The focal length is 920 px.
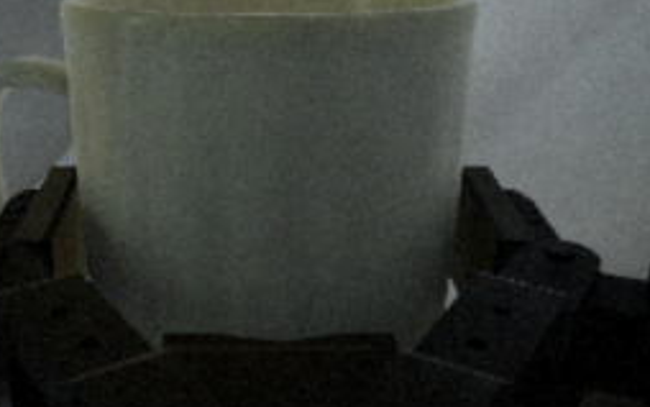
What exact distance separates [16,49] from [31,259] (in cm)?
47.1

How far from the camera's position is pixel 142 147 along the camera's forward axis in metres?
0.144

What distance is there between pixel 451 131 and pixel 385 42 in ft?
0.085

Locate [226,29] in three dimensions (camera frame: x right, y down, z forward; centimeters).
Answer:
(-1.4, -2.6, 13.3)

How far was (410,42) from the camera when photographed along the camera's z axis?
5.60 inches

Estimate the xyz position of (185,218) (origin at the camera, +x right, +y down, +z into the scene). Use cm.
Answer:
(-2.2, 0.2, 14.5)

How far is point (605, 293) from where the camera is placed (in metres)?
0.146

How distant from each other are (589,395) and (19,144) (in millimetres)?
466

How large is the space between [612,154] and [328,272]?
0.192 m

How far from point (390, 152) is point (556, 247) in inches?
1.14

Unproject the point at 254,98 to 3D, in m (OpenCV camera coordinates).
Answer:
(-0.011, -0.016, 0.136)

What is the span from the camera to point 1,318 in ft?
0.381

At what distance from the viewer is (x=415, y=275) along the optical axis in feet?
0.521

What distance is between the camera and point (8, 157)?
1.988ft

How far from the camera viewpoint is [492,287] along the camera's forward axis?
0.409 ft

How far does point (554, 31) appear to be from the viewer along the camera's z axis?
0.405 m

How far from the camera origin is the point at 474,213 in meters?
0.167

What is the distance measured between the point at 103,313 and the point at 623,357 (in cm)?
7.8
